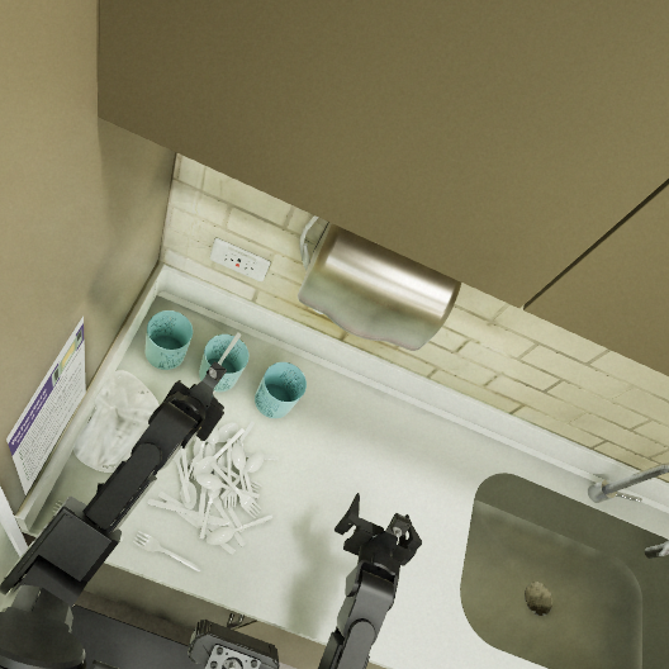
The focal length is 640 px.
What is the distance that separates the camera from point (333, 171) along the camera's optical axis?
63.1cm

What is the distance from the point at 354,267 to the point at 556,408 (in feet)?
2.167

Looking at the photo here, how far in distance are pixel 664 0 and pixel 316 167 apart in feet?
1.031

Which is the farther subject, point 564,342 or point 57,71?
point 564,342

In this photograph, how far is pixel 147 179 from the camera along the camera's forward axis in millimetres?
982

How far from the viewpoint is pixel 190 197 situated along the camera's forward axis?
1.178 meters

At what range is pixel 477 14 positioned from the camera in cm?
47.4

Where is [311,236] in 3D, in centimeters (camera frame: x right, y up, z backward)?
(-4.3, 18.0, -117.7)

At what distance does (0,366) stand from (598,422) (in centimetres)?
120.4

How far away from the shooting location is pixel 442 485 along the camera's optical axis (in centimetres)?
145.0

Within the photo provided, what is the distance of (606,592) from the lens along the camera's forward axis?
1.682 m

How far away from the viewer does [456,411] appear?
151.7cm

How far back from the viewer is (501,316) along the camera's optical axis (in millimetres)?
1216

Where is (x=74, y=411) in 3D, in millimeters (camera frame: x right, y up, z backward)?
(-472, -139, -1143)

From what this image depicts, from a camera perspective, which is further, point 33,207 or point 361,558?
point 361,558

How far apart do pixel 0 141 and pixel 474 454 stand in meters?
1.263

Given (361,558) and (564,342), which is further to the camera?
(564,342)
